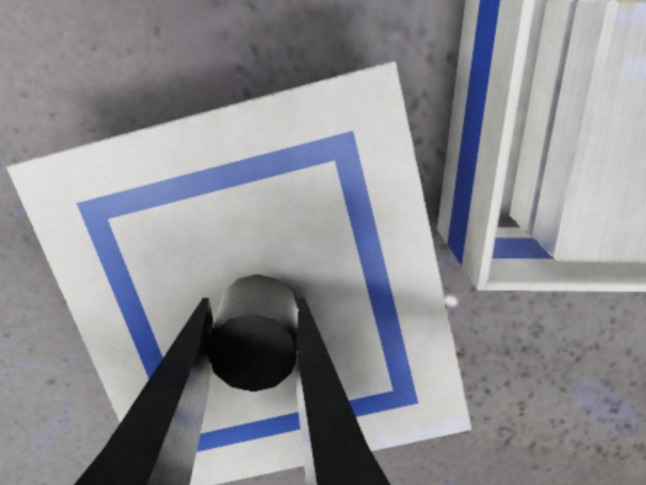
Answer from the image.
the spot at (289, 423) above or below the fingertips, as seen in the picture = below
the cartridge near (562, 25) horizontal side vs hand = right
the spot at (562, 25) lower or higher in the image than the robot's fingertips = higher
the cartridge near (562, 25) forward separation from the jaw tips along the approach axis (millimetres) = 60
